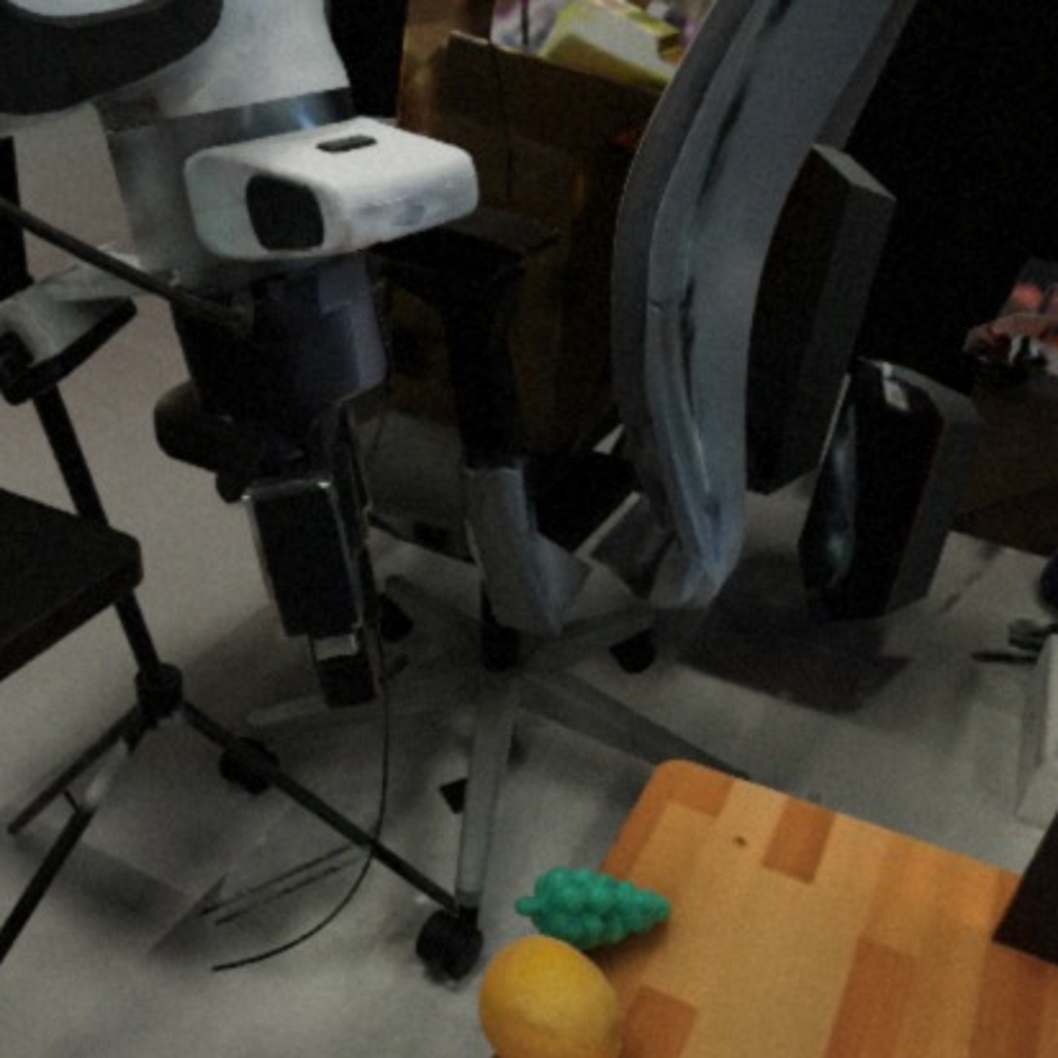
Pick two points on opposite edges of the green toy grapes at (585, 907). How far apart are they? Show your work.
Physical size ≈ 6.2 cm
Endpoints: (534, 886), (643, 932)
Size in the image = sqrt((643 - 534)^2 + (932 - 886)^2) = 118 px
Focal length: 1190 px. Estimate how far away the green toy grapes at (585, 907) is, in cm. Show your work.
Distance from the camera = focal length * physical size / size in the image = 1190 * 6.2 / 118 = 62.5 cm
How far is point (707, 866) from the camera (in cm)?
66.0
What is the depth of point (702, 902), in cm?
63.8
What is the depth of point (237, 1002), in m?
1.256
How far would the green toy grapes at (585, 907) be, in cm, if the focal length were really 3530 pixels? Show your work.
Distance from the camera = focal length * physical size / size in the image = 3530 * 6.2 / 118 = 185.5 cm
